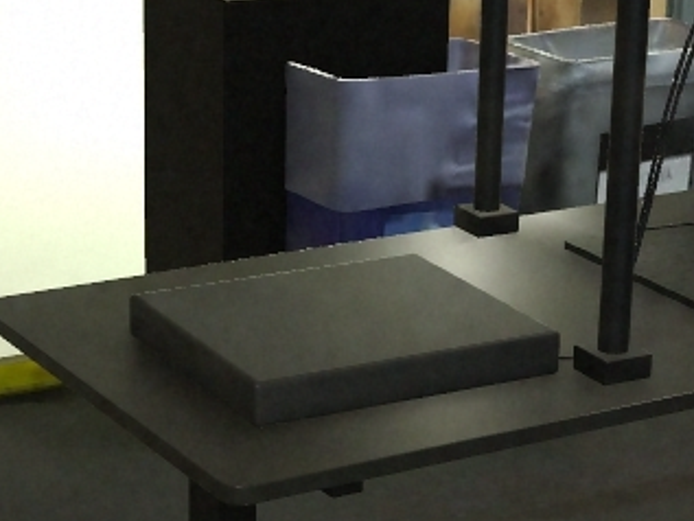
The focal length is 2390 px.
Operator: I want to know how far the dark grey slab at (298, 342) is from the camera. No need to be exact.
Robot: approx. 2.4 meters
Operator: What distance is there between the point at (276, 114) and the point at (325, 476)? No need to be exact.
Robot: approx. 2.6 meters
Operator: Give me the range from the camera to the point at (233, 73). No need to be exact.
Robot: approx. 4.7 meters
